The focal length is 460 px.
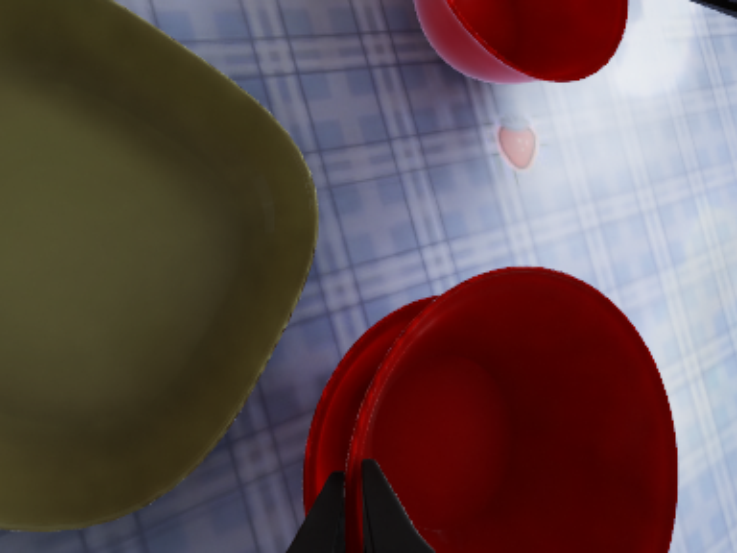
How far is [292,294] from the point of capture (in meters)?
0.154

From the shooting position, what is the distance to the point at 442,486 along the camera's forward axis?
157mm

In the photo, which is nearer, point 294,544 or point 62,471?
point 294,544

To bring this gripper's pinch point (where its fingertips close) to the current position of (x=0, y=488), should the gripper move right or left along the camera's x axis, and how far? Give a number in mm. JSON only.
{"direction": "left", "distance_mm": 98}

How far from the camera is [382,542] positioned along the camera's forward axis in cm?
6.9

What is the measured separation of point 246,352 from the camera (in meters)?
0.154

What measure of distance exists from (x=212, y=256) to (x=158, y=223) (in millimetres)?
22

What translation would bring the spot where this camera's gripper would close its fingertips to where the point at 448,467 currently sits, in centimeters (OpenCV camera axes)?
(3.1, 1.6, 5.1)

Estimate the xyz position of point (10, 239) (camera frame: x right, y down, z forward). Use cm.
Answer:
(-11.5, -1.2, 14.3)

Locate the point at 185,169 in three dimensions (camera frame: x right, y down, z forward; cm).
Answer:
(-6.8, -4.0, 16.8)

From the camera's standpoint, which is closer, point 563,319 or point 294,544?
point 294,544

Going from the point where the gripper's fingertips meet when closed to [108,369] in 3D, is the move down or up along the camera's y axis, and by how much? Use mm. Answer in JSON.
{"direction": "up", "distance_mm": 18}

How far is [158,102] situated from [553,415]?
0.181 metres

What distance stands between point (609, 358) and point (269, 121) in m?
0.136

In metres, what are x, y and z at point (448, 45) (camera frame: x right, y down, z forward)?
(0.034, -0.099, 0.198)

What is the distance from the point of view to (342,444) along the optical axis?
18.0cm

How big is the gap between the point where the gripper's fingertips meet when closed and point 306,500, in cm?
3.0

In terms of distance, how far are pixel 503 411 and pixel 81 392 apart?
0.480ft

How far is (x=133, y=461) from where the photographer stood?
142 millimetres

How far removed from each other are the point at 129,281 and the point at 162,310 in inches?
0.58

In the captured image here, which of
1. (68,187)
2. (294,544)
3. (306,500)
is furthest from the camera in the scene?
(68,187)

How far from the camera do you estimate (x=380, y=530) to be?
72 millimetres

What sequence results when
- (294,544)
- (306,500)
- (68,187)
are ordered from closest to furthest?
(294,544) → (306,500) → (68,187)

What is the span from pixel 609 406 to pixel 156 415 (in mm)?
152

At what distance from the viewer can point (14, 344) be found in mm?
141

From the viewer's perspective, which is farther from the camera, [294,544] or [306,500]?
[306,500]

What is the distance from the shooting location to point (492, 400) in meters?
0.169
